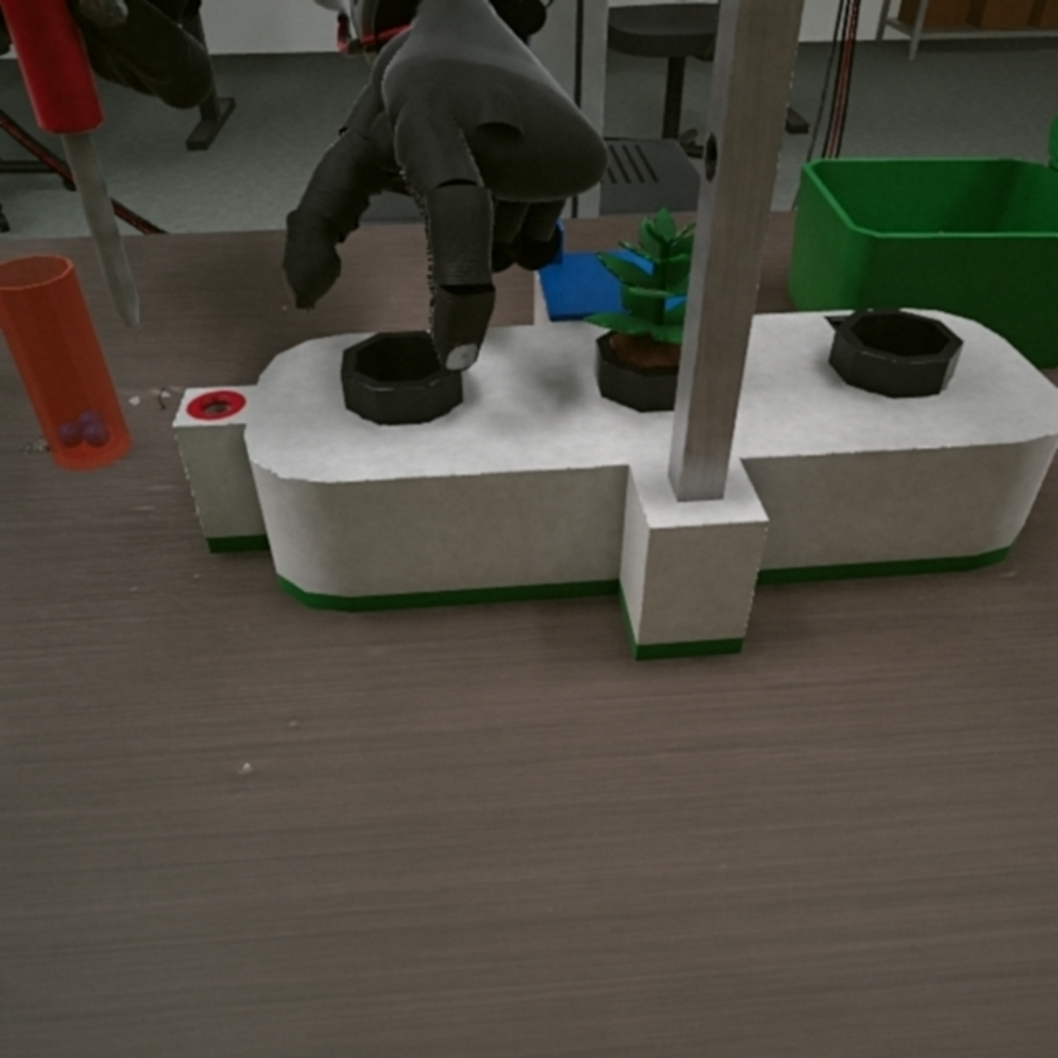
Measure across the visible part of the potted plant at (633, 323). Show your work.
Physical size ≈ 7.1 cm
Edge pixels: (624, 406), (645, 216)
Size in the image = sqrt((645 - 624)^2 + (406 - 216)^2) = 191 px
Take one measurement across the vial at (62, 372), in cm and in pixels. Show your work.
Physical size ≈ 9.8 cm
Edge pixels: (24, 258), (94, 469)
Size in the image = sqrt((94 - 24)^2 + (469 - 258)^2) = 222 px
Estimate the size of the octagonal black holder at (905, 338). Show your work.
Physical size ≈ 4.8 cm
Edge pixels: (833, 338), (955, 369)
Size in the image = sqrt((955 - 833)^2 + (369 - 338)^2) = 126 px
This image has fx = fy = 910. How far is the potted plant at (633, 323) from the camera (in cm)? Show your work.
Distance = focal length * physical size / size in the image = 910 * 7.1 / 191 = 33.8 cm
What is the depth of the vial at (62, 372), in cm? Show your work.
Distance = focal length * physical size / size in the image = 910 * 9.8 / 222 = 40.2 cm
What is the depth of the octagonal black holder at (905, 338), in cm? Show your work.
Distance = focal length * physical size / size in the image = 910 * 4.8 / 126 = 34.7 cm
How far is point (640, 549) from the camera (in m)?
0.313
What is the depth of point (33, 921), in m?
0.260
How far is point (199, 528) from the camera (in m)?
0.400
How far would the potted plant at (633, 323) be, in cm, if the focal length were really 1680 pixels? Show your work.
Distance = focal length * physical size / size in the image = 1680 * 7.1 / 191 = 62.5 cm
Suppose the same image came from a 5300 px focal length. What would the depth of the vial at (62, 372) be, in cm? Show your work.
Distance = focal length * physical size / size in the image = 5300 * 9.8 / 222 = 234.0 cm
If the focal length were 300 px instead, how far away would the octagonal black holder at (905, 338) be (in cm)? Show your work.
Distance = focal length * physical size / size in the image = 300 * 4.8 / 126 = 11.4 cm
